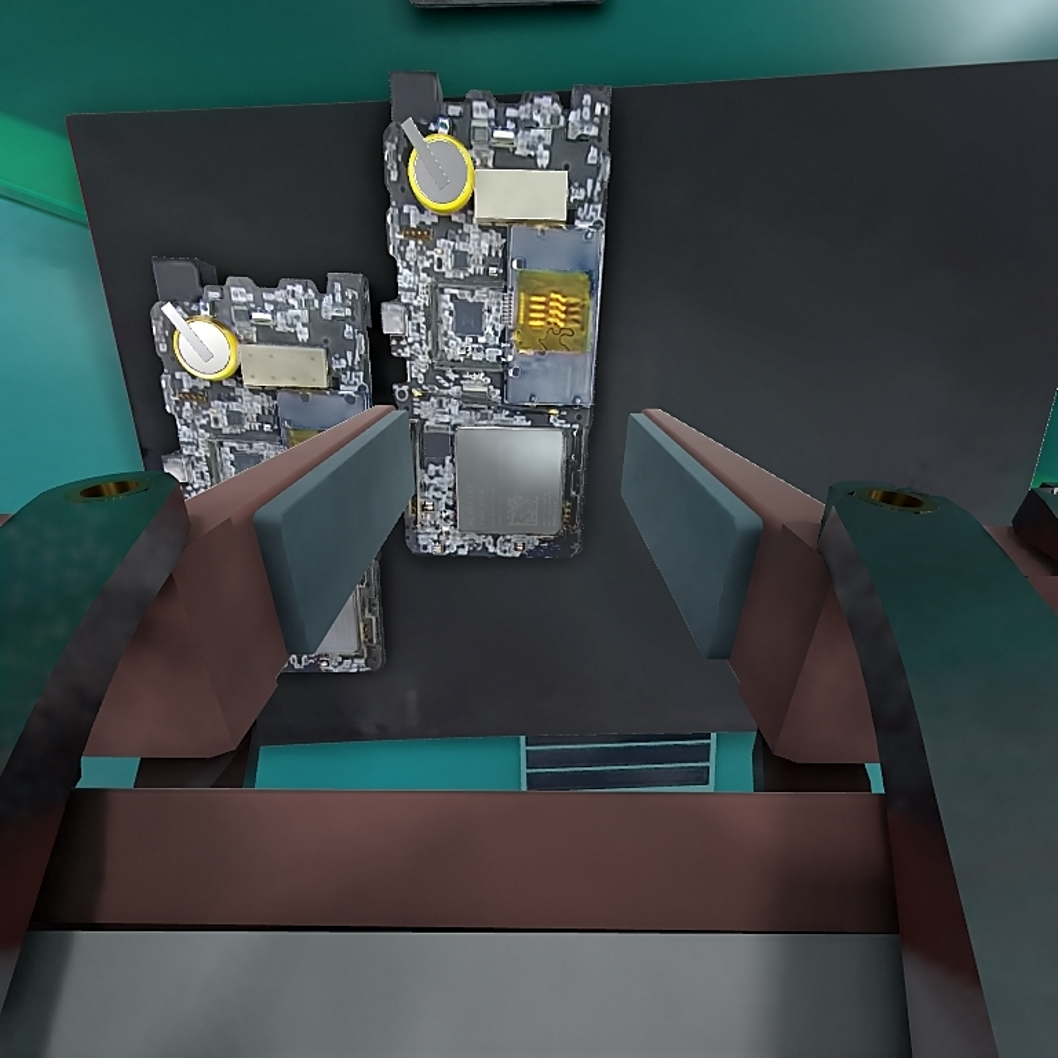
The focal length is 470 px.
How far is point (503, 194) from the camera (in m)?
0.15
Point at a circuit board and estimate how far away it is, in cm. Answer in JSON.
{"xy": [513, 449], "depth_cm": 17.4}
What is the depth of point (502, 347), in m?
0.17
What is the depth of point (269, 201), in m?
0.16
